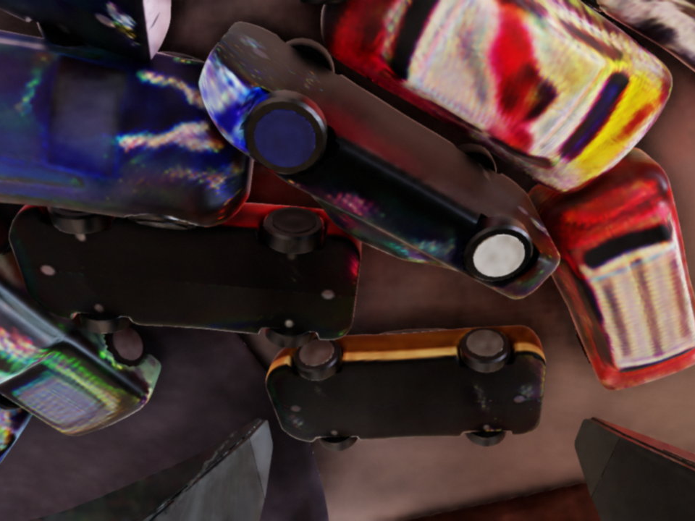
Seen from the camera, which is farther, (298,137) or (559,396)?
(559,396)

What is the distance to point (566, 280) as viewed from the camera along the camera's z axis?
0.110 m

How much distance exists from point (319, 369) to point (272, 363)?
0.014m

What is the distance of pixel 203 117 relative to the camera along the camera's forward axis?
9.0 cm

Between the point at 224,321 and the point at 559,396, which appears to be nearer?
the point at 224,321

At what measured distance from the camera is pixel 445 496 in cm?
19.4

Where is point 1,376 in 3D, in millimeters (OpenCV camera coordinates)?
(-70, 24, 110)

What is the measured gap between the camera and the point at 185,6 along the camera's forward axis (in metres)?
0.095

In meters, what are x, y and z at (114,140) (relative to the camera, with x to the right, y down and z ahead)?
(-0.037, -0.019, 0.086)

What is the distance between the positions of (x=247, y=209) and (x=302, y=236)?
0.57 inches

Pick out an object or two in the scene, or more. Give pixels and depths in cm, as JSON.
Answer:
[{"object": "dark toy car", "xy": [440, 190], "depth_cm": 8.3}, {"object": "overturned toy car", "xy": [420, 388], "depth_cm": 12.8}]

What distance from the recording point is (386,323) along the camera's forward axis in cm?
14.1

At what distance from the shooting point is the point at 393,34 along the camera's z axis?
0.079 meters

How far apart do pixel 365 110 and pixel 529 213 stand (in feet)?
0.125

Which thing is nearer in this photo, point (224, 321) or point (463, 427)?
point (224, 321)

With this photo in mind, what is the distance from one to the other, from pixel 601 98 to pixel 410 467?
5.60 inches

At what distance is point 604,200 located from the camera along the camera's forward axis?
0.327 ft

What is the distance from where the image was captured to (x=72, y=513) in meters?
0.071
